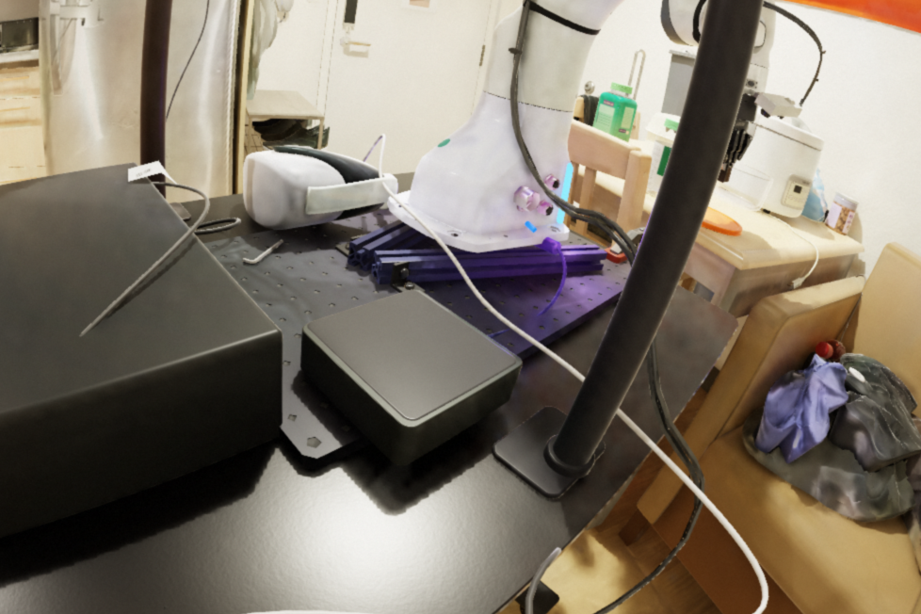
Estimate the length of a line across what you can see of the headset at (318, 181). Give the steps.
Actual size ≈ 8.7 cm
Endpoints: (314, 148), (325, 223)
Size in pixels = √((325 - 314)² + (223 - 148)²) = 76 px
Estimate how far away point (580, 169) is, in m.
1.03
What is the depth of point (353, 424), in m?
0.31
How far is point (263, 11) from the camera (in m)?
1.90
